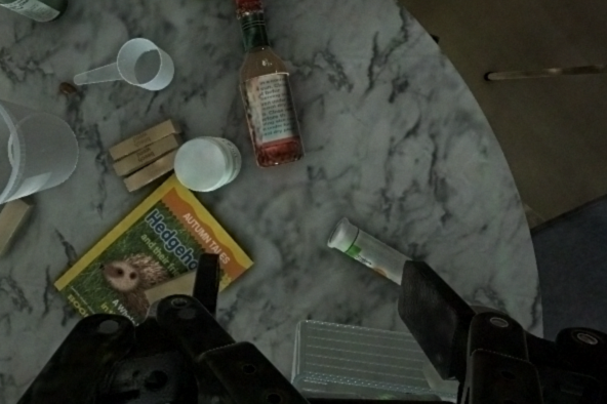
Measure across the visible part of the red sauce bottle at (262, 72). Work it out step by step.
Real size ≈ 16.2 cm
Edges: (248, 2), (281, 164)
Size in the image = √((281 - 248)² + (164 - 2)²) = 165 px
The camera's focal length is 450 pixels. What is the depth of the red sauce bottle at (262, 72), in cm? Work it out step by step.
Depth = focal length × real size / size in the image = 450 × 16.2 / 165 = 44.2 cm
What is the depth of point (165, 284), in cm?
48.7
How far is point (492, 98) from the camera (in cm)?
114.7
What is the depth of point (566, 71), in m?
0.889
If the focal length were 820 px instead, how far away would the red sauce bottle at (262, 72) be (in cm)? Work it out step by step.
Depth = focal length × real size / size in the image = 820 × 16.2 / 165 = 80.5 cm
